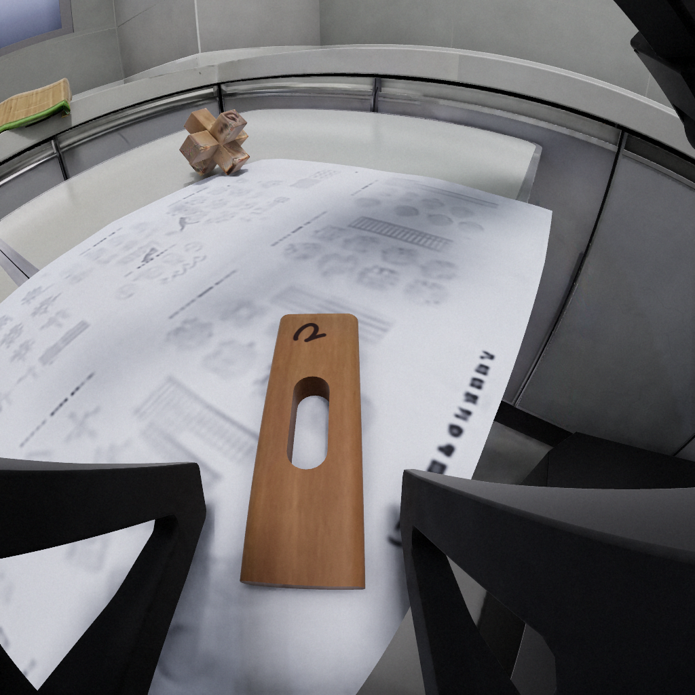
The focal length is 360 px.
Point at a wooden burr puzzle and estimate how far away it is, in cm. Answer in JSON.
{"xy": [203, 144], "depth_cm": 24.7}
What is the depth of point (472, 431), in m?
0.101
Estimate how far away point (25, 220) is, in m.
0.286
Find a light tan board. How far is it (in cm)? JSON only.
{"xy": [37, 113], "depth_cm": 35.5}
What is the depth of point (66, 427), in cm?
10.2
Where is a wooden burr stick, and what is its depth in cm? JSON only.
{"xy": [326, 531], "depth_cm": 7.5}
